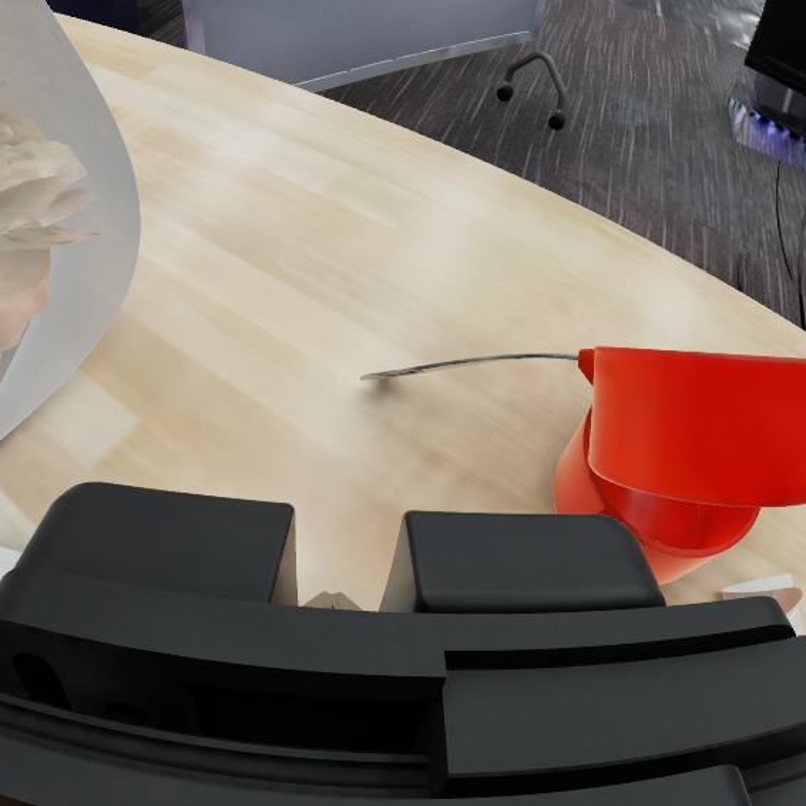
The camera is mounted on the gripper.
1. Would you say the spot at (228, 188) is left or right of the gripper?
A. right
B. left
B
2. Lateral offset, tool tip to the spot at (352, 513)?
0.5 centimetres right.
3. By how much should the gripper move forward to bring its tips level with the spot at (228, 188)?
A. 17.8 centimetres
B. 30.7 centimetres
A
4. How far left or right of the fingertips is the spot at (359, 578)?
0.8 centimetres right.
5. How far above or below the gripper's pointing line is the spot at (228, 188) in the wrist camera image?
A. 6.6 centimetres up
B. 6.6 centimetres down
A
